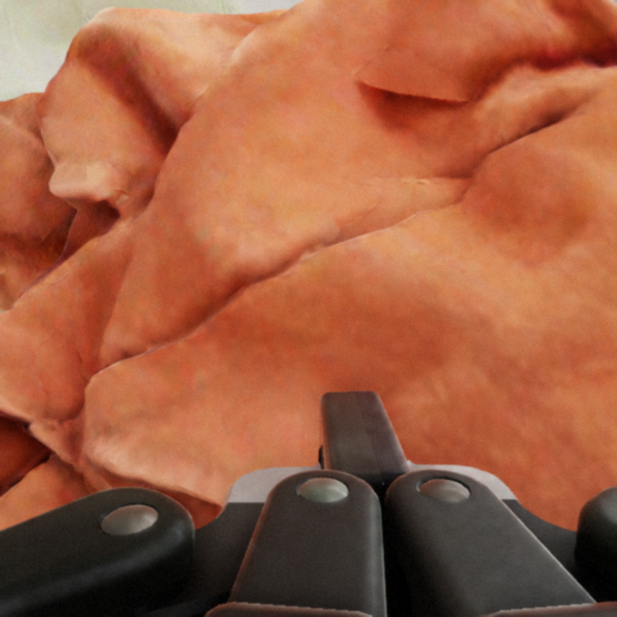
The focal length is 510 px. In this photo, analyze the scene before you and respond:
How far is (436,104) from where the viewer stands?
17.0 cm

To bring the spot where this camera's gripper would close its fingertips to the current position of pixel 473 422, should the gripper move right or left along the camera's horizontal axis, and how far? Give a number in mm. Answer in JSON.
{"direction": "right", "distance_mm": 30}

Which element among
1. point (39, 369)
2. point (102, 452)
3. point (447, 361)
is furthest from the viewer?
point (39, 369)

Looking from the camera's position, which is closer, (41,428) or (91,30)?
(41,428)

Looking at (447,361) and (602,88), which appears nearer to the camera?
(447,361)

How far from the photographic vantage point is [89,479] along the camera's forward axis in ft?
0.519

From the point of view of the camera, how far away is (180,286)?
151 millimetres

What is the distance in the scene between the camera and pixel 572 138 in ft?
0.481

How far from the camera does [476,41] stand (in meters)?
0.164

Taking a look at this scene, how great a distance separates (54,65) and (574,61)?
31.5 centimetres

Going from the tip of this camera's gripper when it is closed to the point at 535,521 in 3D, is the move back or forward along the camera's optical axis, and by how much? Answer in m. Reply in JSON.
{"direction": "back", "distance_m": 0.042}

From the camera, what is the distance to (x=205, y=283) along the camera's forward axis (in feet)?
0.479

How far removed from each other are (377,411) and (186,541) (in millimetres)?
44

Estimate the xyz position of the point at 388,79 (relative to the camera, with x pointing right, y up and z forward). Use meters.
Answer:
(0.026, 0.075, 0.169)

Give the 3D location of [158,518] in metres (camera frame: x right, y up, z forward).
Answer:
(-0.014, -0.020, 0.048)

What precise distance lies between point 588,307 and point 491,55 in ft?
0.303

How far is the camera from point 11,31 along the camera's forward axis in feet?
1.141

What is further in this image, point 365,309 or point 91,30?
point 91,30

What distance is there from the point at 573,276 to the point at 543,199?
26 mm

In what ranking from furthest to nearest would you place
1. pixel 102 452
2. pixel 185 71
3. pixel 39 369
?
pixel 185 71 → pixel 39 369 → pixel 102 452

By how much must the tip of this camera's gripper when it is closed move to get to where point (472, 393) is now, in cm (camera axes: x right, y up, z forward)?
(3.0, 0.6, 1.8)

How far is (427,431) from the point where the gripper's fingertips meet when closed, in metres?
0.029

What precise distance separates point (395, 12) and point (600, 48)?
0.067 metres

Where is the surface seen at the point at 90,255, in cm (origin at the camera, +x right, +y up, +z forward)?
(-7.5, 1.8, 17.6)

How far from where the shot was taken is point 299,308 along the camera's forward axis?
0.440 ft

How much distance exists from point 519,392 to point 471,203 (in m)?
0.060

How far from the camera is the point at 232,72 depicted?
171mm
